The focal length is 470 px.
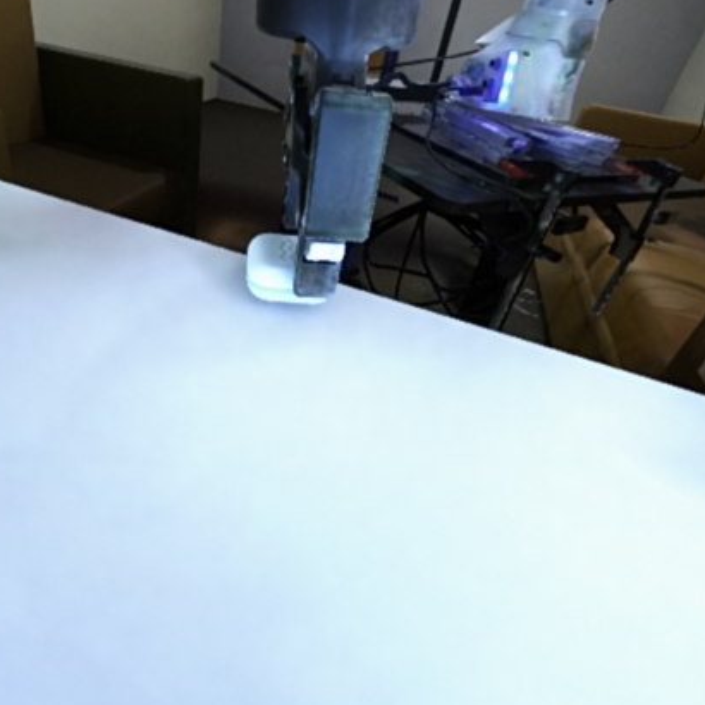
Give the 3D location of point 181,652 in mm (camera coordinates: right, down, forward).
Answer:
(-45, 74, 126)

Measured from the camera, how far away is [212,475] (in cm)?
16.5

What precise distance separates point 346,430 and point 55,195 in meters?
1.145

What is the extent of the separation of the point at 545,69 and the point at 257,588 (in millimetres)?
792

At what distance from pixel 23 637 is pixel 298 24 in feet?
0.711

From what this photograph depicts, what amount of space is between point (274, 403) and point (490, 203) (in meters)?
0.488

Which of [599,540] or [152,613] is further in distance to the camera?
[599,540]

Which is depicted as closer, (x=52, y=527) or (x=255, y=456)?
(x=52, y=527)

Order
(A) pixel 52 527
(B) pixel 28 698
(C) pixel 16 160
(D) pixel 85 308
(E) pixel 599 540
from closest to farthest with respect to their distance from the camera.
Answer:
(B) pixel 28 698 < (A) pixel 52 527 < (E) pixel 599 540 < (D) pixel 85 308 < (C) pixel 16 160

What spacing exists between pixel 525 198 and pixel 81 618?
637 mm

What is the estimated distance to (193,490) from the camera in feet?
0.520

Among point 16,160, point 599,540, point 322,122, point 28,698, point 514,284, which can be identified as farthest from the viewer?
point 16,160

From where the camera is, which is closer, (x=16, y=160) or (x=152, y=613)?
(x=152, y=613)

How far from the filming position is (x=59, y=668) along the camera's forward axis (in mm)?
116

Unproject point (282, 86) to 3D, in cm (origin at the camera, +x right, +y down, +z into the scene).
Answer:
(-16.4, -62.4, 98.9)

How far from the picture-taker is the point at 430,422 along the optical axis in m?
0.211

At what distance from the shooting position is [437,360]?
0.245 meters

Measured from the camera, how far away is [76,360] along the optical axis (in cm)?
18.7

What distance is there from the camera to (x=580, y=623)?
16.3 cm

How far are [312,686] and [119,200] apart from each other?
3.850 feet

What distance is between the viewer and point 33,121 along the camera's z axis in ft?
3.991

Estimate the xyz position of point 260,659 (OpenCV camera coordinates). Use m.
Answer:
(-0.025, 0.076, 0.131)

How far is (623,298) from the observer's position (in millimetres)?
1228
